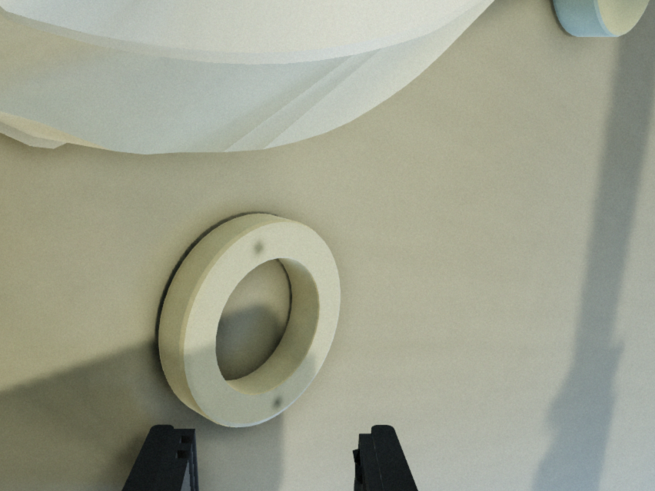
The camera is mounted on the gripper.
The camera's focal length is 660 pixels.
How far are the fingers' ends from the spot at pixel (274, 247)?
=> approx 37mm
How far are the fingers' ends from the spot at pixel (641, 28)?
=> approx 200mm
